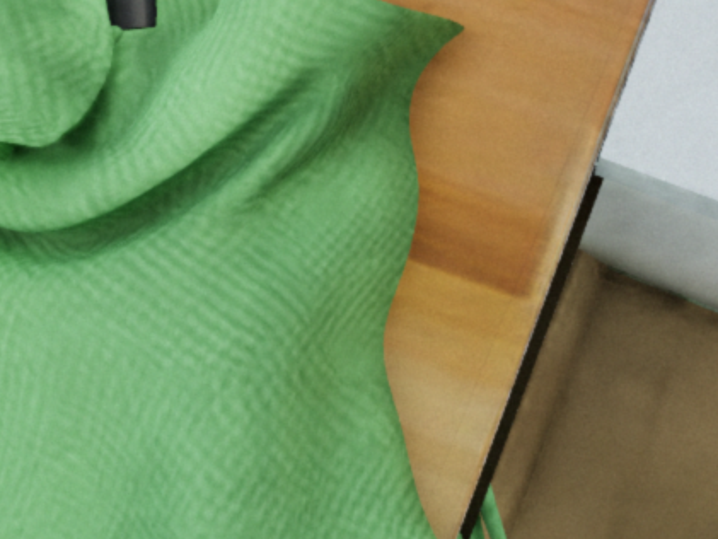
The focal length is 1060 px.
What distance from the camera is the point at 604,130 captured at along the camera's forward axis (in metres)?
0.17

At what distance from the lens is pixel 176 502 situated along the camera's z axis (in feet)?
0.49

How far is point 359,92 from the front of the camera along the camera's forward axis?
0.16 metres

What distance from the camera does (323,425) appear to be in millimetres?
158

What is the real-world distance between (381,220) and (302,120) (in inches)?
0.85

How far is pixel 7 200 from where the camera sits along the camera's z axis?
15.8cm

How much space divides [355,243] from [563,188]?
0.04 meters

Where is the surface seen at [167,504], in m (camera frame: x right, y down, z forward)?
(-0.027, 0.033, 0.151)

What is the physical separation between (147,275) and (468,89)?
59mm

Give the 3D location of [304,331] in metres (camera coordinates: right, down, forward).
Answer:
(-0.008, 0.009, 0.156)

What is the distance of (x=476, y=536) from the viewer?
18.1 centimetres

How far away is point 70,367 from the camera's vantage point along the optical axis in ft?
0.51

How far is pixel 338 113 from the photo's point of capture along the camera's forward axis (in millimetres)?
156

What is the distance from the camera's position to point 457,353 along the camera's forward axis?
0.546 ft

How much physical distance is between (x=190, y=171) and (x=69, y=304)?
0.03 metres

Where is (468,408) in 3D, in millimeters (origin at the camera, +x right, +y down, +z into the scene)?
(17, 22, 165)
